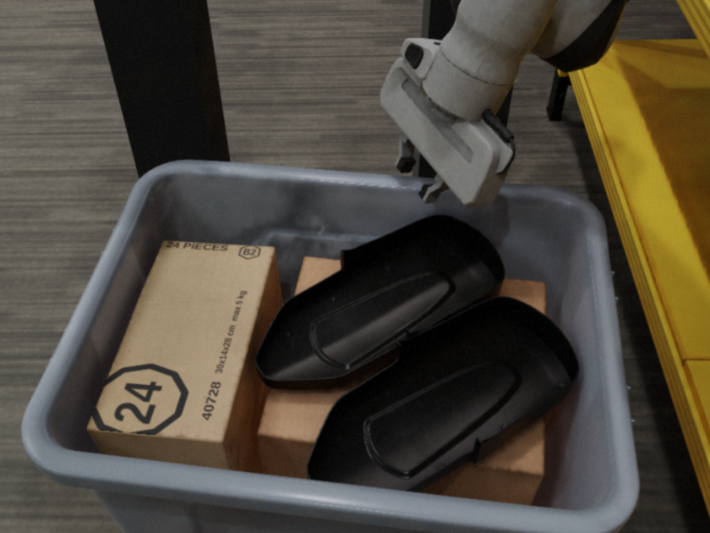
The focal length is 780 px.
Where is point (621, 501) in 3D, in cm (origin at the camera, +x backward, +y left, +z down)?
(-69.3, -23.4, 20.6)

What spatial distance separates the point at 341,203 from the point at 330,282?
0.12 metres

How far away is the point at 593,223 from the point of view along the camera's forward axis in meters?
0.94

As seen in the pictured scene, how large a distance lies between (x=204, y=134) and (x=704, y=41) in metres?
0.78

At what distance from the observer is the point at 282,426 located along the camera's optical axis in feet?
2.77

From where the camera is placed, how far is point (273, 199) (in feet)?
3.34

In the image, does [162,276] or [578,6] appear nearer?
[578,6]

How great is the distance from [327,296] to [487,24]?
0.36 m

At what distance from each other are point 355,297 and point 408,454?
217mm

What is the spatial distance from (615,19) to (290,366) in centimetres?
51.0

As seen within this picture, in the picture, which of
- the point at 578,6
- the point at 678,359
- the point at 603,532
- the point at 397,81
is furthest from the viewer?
the point at 678,359

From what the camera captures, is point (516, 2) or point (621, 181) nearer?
point (516, 2)

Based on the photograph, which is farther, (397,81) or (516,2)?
(397,81)

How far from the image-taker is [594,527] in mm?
676

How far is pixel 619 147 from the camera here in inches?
60.72

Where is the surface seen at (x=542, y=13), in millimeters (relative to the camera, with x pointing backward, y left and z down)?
(-770, -180, -243)

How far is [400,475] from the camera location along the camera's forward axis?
798 mm

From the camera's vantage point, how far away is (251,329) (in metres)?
0.88

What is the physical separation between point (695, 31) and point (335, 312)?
0.65 metres

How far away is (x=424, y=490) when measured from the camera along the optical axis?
2.849 ft

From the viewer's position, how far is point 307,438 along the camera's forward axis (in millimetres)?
834

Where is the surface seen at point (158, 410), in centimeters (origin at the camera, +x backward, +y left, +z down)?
(-80.1, 20.3, 14.9)

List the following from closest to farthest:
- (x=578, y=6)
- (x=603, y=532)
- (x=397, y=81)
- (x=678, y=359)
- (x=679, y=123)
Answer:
1. (x=603, y=532)
2. (x=578, y=6)
3. (x=397, y=81)
4. (x=678, y=359)
5. (x=679, y=123)
